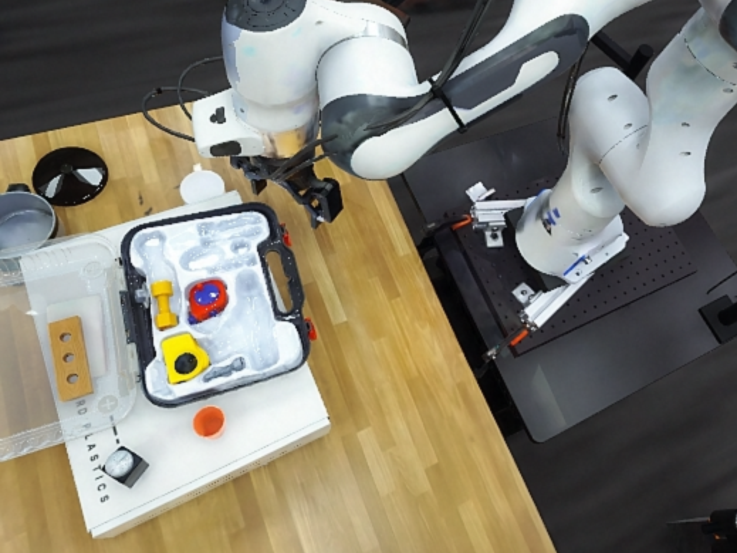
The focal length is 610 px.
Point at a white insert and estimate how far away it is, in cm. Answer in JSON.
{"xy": [159, 258], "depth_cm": 92.9}
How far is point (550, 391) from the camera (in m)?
1.116
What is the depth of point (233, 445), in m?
0.865
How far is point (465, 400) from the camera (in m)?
1.077
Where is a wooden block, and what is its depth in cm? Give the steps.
Location: (60, 330)
Edge pixels: (63, 319), (77, 399)
Size in the image = √((77 − 63)² + (399 − 319)²) = 81 px
Actual size ≈ 11.6 cm
Distance from the camera = focal length × actual size / size in the image = 610 × 11.6 / 81 = 87.4 cm
